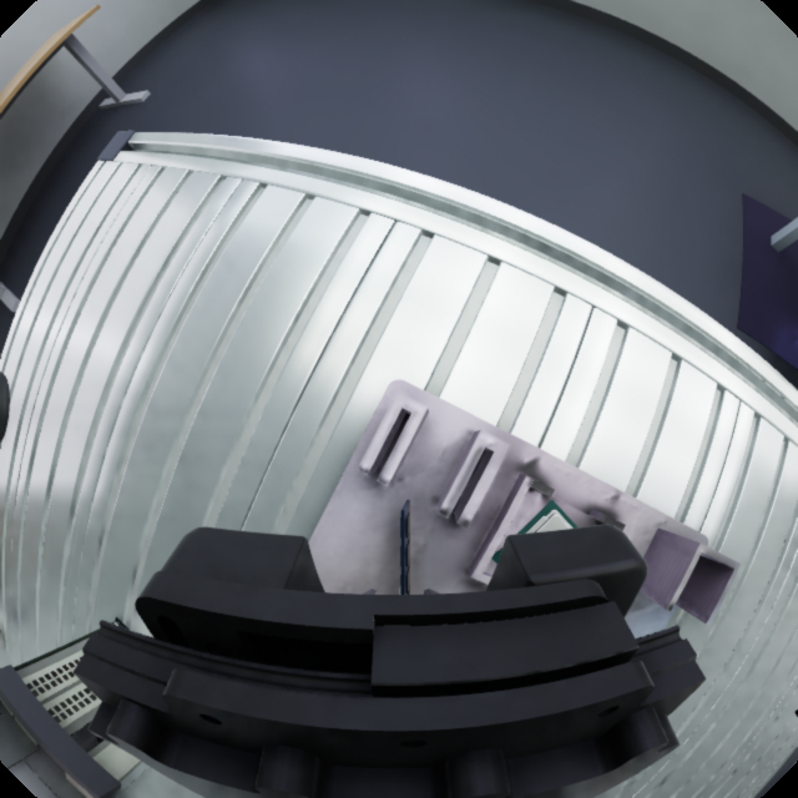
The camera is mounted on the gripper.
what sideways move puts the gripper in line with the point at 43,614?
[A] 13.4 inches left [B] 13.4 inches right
A
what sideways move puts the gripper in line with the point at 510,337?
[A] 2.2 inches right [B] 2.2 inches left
A
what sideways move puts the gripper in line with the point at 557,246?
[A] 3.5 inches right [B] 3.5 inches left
A
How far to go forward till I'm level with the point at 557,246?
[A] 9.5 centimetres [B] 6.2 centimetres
A
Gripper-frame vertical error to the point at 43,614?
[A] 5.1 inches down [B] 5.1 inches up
A
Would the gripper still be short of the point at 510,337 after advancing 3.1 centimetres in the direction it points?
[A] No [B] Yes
B
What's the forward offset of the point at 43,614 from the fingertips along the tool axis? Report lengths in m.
0.007 metres
